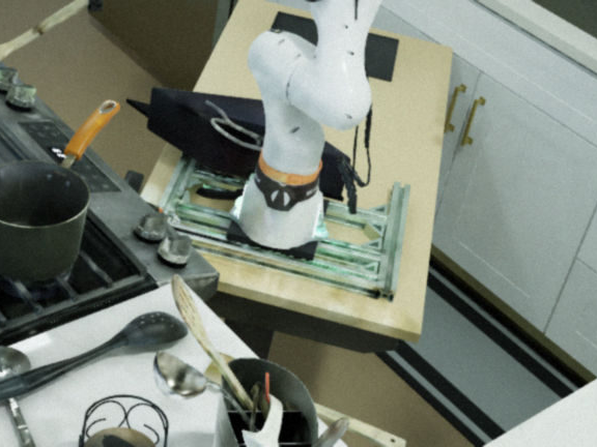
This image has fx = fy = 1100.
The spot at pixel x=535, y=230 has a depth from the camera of 296 cm.
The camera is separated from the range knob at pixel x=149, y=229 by 180 cm.
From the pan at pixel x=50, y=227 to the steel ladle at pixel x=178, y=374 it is 37 cm.
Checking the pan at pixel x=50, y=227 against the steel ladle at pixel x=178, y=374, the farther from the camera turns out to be the pan.
